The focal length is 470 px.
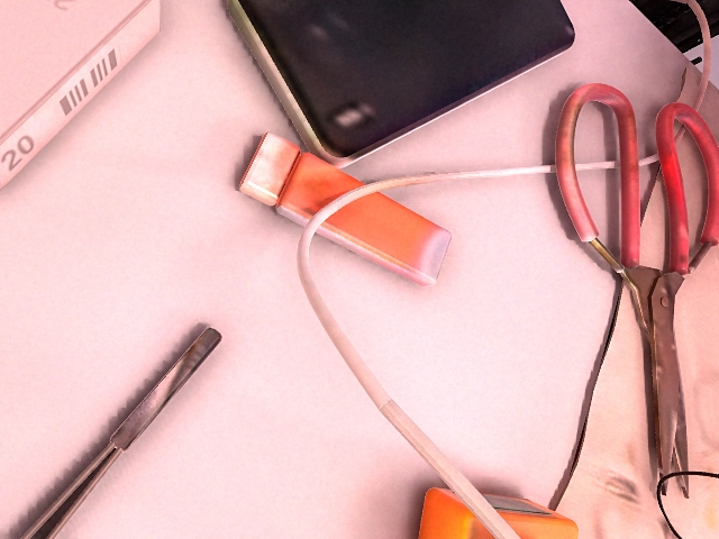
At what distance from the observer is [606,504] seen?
0.219 metres

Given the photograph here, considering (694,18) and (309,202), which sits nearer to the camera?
(309,202)

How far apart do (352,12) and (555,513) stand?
217 mm

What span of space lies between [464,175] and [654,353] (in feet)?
0.438

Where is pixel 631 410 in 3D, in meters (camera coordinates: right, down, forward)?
(0.134, 0.070, 0.232)

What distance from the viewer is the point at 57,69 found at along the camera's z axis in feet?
0.448

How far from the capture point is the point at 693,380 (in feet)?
0.826

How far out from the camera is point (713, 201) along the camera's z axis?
0.268 metres

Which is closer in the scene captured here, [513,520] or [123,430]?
[123,430]

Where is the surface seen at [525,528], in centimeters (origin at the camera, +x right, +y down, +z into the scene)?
(6.0, 9.4, 17.2)

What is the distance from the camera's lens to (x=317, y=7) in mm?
186

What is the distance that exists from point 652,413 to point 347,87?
216mm

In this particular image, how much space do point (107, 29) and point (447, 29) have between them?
0.138m

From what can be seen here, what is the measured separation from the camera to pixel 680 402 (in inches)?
9.47

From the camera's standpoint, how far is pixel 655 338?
0.774ft

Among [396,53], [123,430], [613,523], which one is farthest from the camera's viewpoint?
[613,523]

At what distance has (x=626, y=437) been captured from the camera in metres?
0.229

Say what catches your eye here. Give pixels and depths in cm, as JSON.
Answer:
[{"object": "orange lighter", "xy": [370, 221], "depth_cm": 18.2}, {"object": "red handled scissors", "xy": [671, 409], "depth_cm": 23.4}, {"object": "white cable", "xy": [316, 299], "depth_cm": 12.1}, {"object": "metal tweezers", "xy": [181, 375], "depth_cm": 15.2}]
